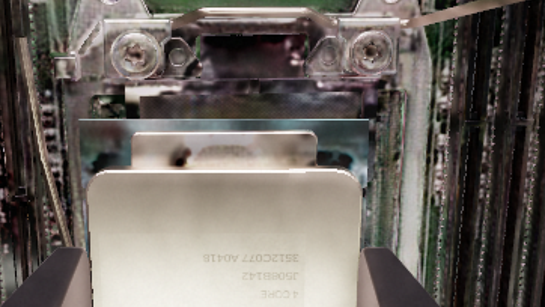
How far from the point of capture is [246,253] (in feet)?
0.329

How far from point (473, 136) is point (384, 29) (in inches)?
1.22

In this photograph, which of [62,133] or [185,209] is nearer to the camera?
[185,209]

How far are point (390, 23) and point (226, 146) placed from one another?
51 mm

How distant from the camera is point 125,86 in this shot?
0.416 ft

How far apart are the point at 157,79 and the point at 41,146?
26 millimetres

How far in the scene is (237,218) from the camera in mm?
99

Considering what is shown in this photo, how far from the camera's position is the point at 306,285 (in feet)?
0.334

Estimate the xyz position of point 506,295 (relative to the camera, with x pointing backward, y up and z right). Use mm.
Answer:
(-148, -32, 53)

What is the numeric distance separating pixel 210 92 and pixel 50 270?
5.2cm

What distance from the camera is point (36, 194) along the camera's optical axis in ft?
0.425

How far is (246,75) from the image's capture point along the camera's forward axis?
0.434 ft

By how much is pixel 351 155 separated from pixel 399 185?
4.4 cm

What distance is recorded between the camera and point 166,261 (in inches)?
3.93

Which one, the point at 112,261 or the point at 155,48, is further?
the point at 155,48

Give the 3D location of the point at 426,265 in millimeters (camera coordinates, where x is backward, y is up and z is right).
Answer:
(-150, -26, 36)

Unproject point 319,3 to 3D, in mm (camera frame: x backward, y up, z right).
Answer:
(-133, 31, 10)

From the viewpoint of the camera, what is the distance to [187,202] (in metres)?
0.098

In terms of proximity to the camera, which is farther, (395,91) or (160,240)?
(395,91)

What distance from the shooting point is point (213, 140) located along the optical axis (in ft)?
0.323
